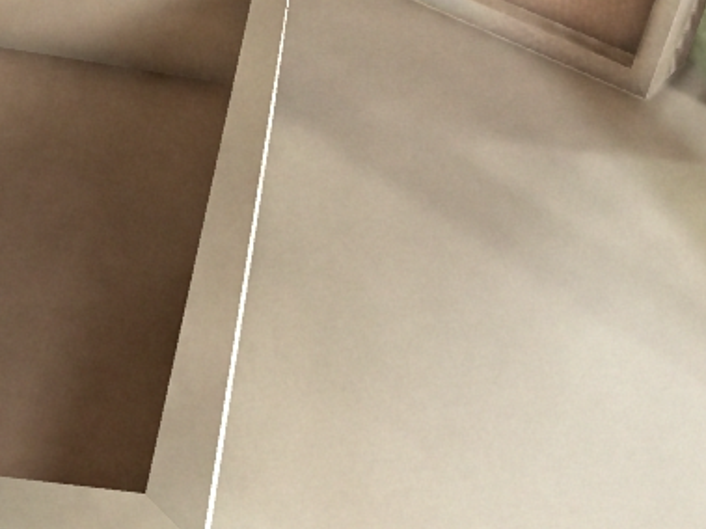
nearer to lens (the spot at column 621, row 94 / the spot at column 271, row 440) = The spot at column 271, row 440.
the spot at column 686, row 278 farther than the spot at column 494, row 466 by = 6.7 cm.
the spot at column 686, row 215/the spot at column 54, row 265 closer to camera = The spot at column 54, row 265.
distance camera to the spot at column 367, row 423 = 24.2 cm.
